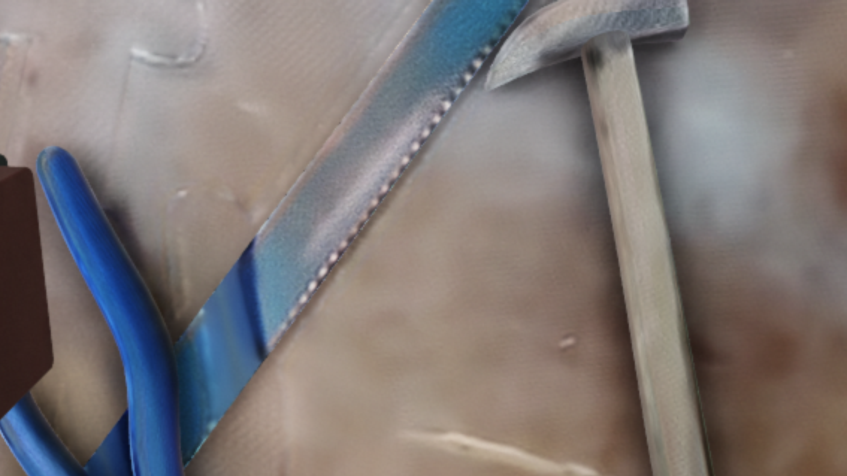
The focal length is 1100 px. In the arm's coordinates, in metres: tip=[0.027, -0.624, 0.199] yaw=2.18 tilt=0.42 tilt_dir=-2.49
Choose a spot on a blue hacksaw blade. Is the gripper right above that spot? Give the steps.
Blue hacksaw blade: at (456, 30)
Spot straight below the gripper: (489, 350)
Gap right in the picture ≈ -0.016 m
Gap up in the picture ≈ 0.105 m
Picture right, in the arm's axes = (cos(yaw), sin(yaw)) = (cos(2.18), sin(2.18)) = (-0.572, 0.820)
Picture up, in the arm's axes = (-sin(yaw), cos(yaw)) = (-0.820, -0.572)
Move = gap right × picture right + gap up × picture up = -0.016 × (-0.572, 0.820) + 0.105 × (-0.820, -0.572) = (-0.077, -0.073) m
New position = tip + move = (0.027, -0.624) + (-0.077, -0.073) = (-0.050, -0.697) m
Distance to move = √((-0.077)² + (-0.073)²) = 0.106 m
Lined up (within 0.02 m)? 0.106 ≥ 0.02, so no
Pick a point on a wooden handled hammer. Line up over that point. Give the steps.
Wooden handled hammer: at (614, 120)
Spot straight below the gripper: (489, 350)
Gap right in the picture ≈ 0.036 m
Gap up in the picture ≈ 0.074 m
Picture right, in the arm's axes = (cos(yaw), sin(yaw)) = (cos(2.18), sin(2.18)) = (-0.572, 0.820)
Picture up, in the arm's axes = (-sin(yaw), cos(yaw)) = (-0.820, -0.572)
Move = gap right × picture right + gap up × picture up = 0.036 × (-0.572, 0.820) + 0.074 × (-0.820, -0.572) = (-0.081, -0.013) m
New position = tip + move = (0.027, -0.624) + (-0.081, -0.013) = (-0.054, -0.637) m
Distance to move = √((-0.081)² + (-0.013)²) = 0.082 m
Lined up before moving (within 0.02 m)? 0.082 ≥ 0.02, so no
